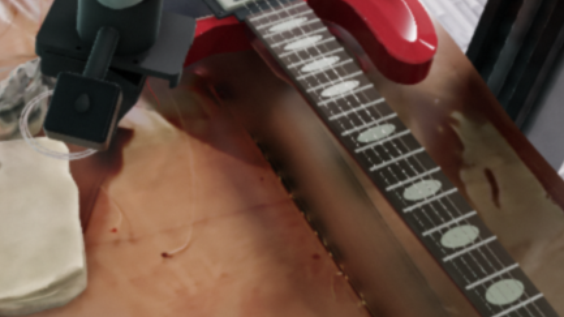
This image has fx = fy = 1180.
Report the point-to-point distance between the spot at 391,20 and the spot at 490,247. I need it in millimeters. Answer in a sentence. The actual distance between the spot at 391,20 and the spot at 490,247 is close to 244 mm.
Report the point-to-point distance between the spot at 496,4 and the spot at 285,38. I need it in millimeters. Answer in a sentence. The actual distance between the spot at 496,4 and the spot at 285,38 is close to 234 mm.
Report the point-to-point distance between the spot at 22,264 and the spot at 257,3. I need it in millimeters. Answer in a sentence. The actual distance between the spot at 22,264 and the spot at 257,3 is close to 296 mm.
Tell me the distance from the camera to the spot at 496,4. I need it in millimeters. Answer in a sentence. The range from the camera to the spot at 496,4 is 1084 mm.
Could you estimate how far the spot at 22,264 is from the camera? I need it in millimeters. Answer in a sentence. The distance from the camera to the spot at 22,264 is 870 mm.
